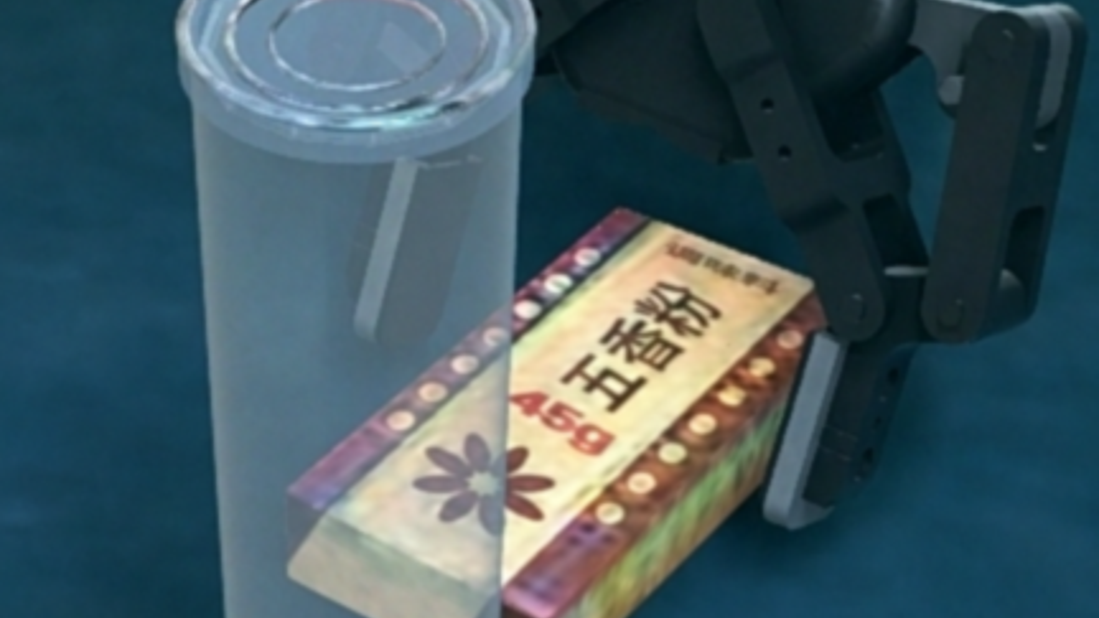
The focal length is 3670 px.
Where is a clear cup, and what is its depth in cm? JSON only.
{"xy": [329, 425], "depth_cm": 55.1}
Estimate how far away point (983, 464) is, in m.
0.717
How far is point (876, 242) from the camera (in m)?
0.672
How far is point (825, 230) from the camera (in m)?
0.655
